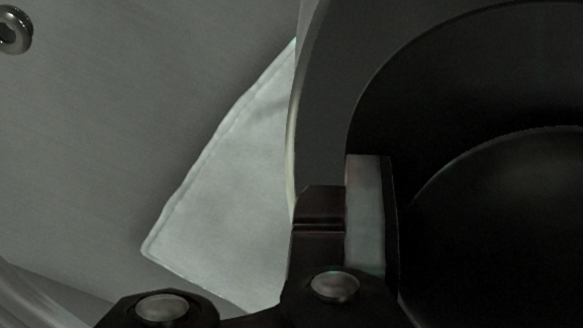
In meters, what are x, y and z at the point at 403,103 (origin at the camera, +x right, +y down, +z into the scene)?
(0.016, -0.009, 0.161)

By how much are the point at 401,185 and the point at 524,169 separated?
0.105 feet

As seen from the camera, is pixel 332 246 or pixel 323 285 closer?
pixel 323 285

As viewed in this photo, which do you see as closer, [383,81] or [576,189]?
[576,189]

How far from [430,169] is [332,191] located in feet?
0.055

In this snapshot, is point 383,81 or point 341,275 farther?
point 383,81

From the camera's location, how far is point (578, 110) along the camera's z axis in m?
0.155

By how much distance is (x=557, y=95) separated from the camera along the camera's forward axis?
155mm

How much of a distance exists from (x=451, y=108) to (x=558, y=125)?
0.016 metres

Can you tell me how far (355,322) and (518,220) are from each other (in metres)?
0.035

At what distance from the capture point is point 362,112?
16.5cm

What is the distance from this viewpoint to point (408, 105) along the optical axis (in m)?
0.161

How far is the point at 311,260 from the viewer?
0.458ft

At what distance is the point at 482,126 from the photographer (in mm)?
157

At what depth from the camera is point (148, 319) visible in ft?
0.380

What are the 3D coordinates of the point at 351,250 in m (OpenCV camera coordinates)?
(0.007, 0.010, 0.135)

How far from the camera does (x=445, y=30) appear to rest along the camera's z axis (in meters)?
0.155

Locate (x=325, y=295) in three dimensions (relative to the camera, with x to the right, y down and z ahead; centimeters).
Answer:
(0.4, 1.4, 12.0)

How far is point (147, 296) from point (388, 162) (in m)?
0.049

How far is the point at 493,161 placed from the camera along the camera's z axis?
143 millimetres

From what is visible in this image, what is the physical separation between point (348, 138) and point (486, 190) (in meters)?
0.032
